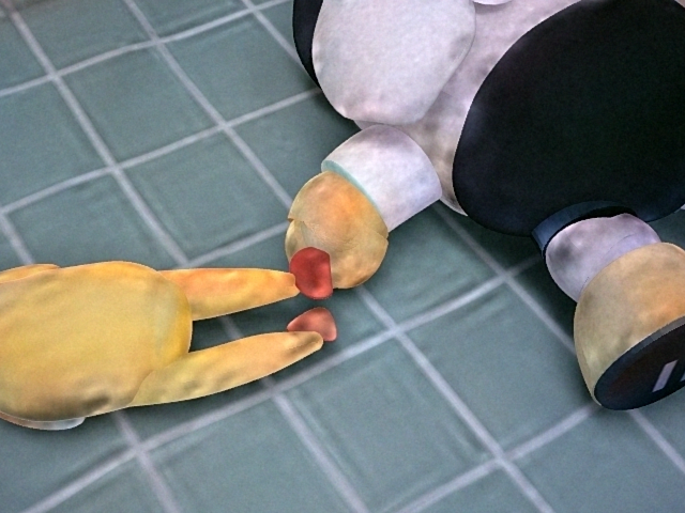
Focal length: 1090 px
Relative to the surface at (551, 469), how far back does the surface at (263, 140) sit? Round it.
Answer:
7 centimeters farther.
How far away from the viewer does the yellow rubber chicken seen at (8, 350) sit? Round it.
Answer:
Its depth is about 25 centimeters.
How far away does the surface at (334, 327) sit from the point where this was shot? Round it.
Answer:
Depth: 28 centimeters.
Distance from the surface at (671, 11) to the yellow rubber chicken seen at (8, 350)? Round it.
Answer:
Looks like 19 centimeters.
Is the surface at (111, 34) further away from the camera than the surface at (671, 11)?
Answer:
yes
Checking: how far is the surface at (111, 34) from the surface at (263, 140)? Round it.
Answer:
Somewhere around 7 centimeters.
